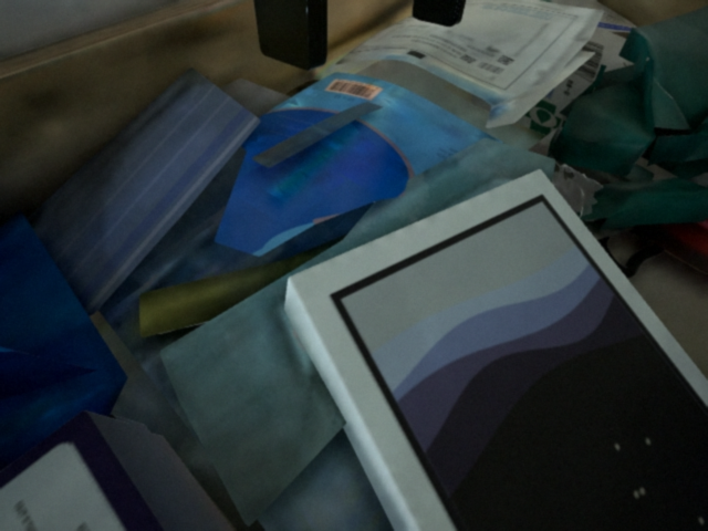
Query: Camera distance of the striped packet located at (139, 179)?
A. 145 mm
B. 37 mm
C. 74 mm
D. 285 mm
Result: A
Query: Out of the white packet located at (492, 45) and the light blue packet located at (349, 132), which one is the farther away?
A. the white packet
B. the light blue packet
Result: A
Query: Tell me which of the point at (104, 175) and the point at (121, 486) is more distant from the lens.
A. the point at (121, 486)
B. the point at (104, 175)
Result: B
